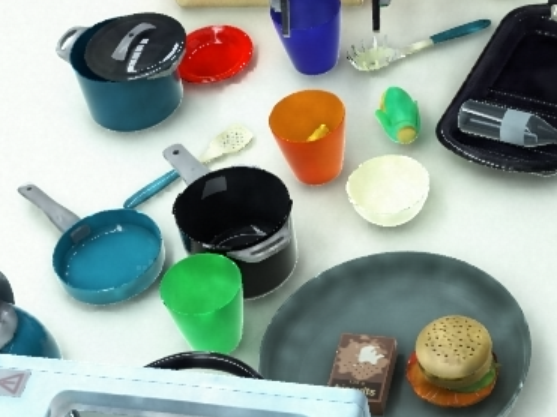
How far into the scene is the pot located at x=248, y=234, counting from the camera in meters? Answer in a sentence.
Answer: The camera sees the pot located at x=248, y=234 at a depth of 1.77 metres.
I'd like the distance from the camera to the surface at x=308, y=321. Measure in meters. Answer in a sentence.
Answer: The camera is separated from the surface at x=308, y=321 by 1.66 metres.
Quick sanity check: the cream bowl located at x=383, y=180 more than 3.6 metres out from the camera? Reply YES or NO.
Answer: NO
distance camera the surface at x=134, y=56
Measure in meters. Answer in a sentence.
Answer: Seen from the camera, the surface at x=134, y=56 lies at a depth of 1.85 metres.
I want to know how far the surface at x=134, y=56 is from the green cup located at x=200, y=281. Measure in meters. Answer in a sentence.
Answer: The vector from the surface at x=134, y=56 to the green cup located at x=200, y=281 has a length of 0.31 metres.
